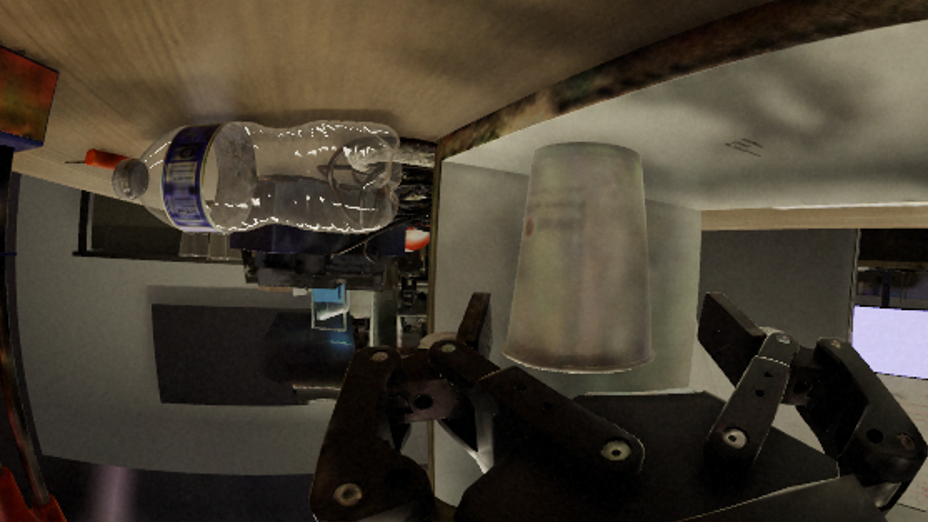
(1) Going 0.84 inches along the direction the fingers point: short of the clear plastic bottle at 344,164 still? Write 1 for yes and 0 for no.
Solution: 1
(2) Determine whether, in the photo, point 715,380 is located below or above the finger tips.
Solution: In the photo, point 715,380 is below the finger tips.
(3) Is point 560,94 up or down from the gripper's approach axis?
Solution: In the gripper's own frame, the vertical direction toward point 560,94 is up.
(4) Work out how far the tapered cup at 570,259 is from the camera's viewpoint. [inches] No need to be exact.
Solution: The camera is 7 inches from the tapered cup at 570,259.
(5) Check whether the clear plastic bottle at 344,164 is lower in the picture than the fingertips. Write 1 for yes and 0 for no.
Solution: 0.
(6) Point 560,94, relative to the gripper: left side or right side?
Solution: Left for point 560,94.
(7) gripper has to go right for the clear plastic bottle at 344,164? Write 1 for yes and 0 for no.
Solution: 0
